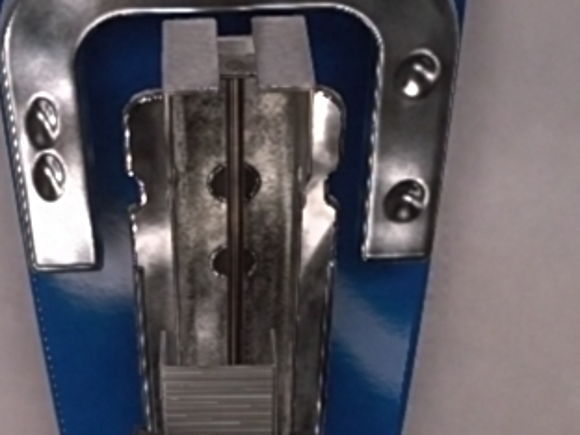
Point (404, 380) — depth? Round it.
19 cm.
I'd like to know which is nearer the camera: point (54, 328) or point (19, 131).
Point (19, 131).
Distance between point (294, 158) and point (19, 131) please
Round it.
3 cm.
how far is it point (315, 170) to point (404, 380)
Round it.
5 cm.
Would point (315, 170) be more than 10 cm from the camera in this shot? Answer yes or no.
Yes.
